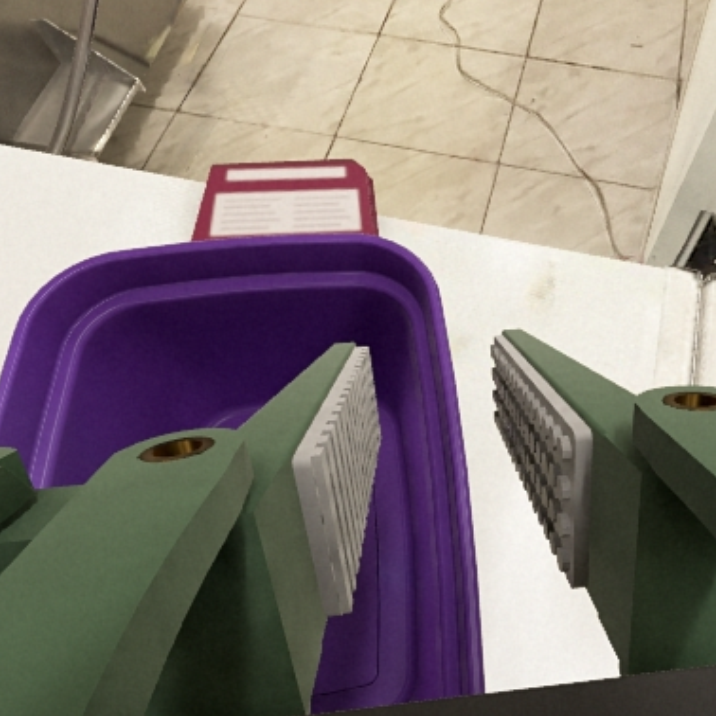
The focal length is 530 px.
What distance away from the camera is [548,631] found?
0.705ft

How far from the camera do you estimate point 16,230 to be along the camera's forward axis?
1.370ft

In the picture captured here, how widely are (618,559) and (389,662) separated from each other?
0.492 ft

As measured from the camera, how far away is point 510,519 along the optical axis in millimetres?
248

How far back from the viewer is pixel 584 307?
311mm

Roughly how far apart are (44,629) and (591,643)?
0.25 m

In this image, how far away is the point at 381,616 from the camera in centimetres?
17.8

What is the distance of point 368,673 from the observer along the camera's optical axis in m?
0.17

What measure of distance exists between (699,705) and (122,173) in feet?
1.52

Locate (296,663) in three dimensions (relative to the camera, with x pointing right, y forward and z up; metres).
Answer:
(-0.006, 0.049, -0.030)

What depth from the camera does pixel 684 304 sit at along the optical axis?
29.9 cm

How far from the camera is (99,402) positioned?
191 mm

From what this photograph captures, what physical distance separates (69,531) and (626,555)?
0.04 metres

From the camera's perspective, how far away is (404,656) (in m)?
0.17

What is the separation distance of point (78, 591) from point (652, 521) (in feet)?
0.14

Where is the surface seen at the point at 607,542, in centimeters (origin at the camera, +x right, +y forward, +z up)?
(2.7, 5.0, -2.0)

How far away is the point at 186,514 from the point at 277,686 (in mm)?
24

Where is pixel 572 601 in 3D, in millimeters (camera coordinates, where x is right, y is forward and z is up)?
(104, 220, -117)
